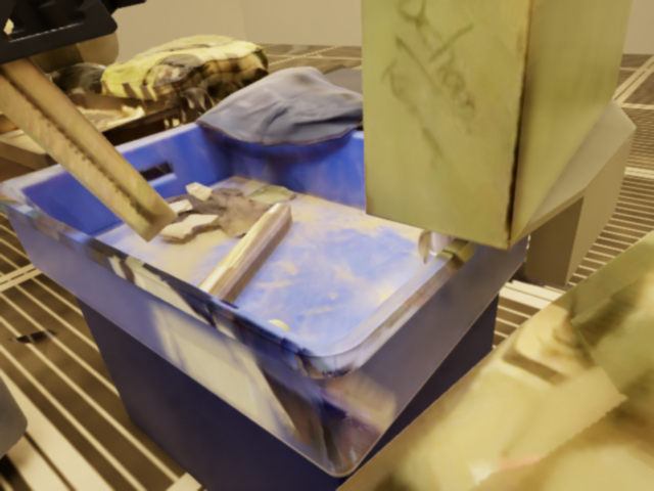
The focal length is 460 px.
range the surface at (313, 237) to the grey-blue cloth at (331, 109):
8.1in
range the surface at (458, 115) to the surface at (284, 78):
25.4in
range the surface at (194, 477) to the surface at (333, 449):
20.1in
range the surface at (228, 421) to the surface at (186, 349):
5.7in
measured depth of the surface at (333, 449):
13.4in
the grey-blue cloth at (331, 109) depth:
28.2in
